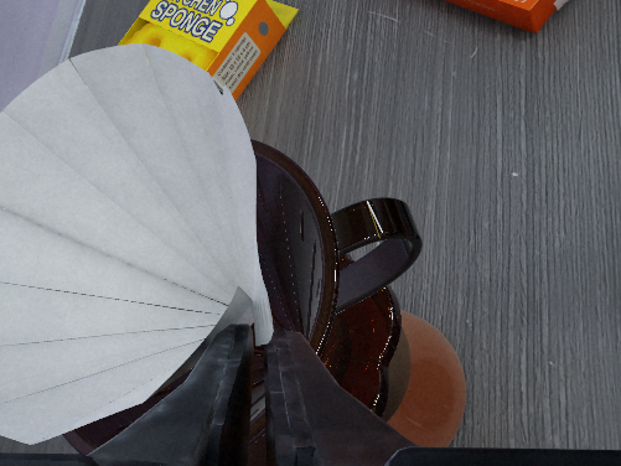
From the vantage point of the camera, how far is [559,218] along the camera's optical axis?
0.37m

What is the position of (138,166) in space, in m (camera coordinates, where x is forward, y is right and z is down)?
(0.202, -0.053, -0.021)

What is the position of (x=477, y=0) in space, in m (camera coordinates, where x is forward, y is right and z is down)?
(0.426, 0.109, -0.152)

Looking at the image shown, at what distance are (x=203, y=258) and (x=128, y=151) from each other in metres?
0.05

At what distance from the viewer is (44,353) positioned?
183mm

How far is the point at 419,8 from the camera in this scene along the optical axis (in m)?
0.46

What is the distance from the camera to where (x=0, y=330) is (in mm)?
184

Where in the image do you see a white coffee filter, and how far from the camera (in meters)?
(135, 162), 0.201 meters

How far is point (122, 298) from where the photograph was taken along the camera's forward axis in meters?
0.21

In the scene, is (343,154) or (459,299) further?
(343,154)

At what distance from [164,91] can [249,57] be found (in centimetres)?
33.1

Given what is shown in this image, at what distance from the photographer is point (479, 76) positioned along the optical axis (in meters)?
0.42

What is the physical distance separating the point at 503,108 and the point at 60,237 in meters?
0.29

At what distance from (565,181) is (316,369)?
30.1 centimetres

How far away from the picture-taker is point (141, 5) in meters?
0.60

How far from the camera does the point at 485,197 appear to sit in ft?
1.28

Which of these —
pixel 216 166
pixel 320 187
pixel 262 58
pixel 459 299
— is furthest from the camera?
pixel 262 58

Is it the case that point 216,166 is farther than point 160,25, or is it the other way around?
point 160,25
